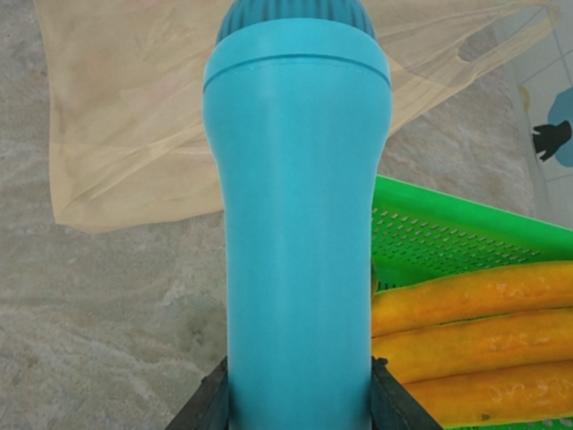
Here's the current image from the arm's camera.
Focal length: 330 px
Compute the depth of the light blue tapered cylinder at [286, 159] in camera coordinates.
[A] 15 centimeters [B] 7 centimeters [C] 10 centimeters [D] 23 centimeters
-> B
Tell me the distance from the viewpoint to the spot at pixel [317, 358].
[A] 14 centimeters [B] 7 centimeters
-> B
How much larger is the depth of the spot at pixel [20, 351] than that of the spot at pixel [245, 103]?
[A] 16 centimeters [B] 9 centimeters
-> A
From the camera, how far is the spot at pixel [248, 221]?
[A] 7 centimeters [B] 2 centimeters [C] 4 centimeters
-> A
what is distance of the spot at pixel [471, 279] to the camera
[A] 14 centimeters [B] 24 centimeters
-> B
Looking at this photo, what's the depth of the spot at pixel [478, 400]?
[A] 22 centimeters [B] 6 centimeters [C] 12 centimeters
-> A
